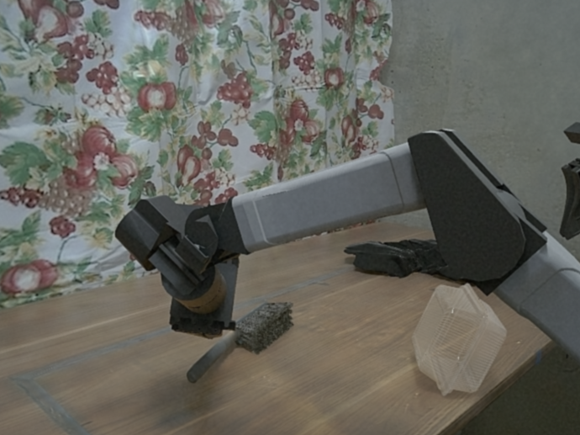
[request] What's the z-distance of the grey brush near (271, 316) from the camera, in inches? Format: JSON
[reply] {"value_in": 35.0}
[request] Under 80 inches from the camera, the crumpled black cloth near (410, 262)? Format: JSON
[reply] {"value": true}
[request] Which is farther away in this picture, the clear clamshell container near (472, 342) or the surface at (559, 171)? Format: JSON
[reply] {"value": "surface at (559, 171)"}
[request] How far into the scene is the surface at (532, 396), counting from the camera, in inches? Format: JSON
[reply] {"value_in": 60.6}
